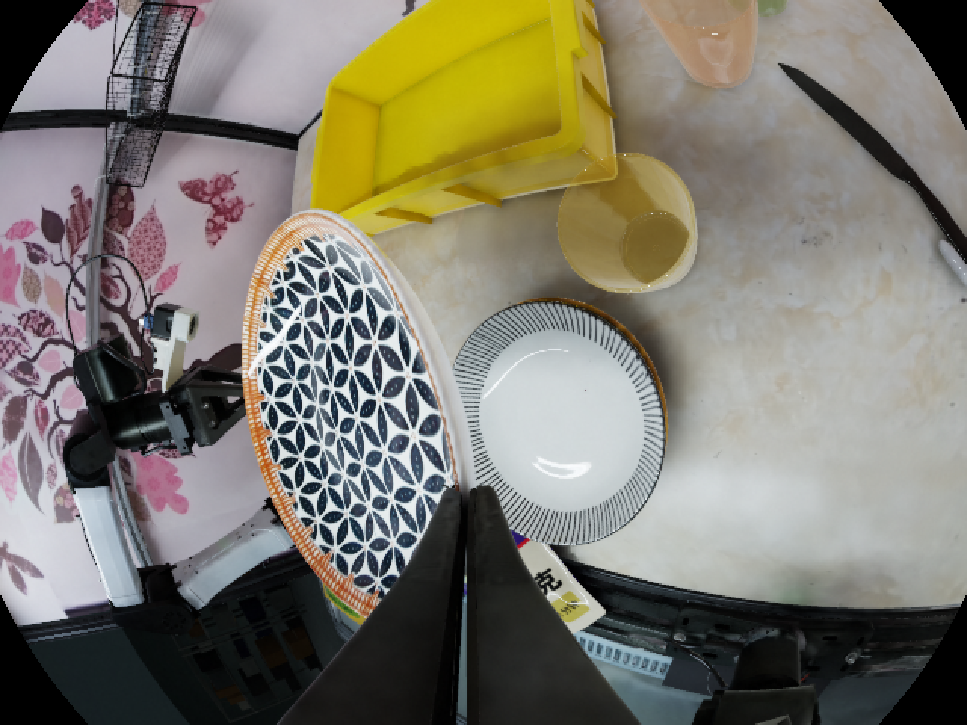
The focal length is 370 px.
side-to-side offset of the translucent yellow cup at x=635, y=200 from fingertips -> Probably 12.1cm to the right.
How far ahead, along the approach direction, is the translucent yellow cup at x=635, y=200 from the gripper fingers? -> 19.5cm forward.
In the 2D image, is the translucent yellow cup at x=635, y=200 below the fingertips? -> No.
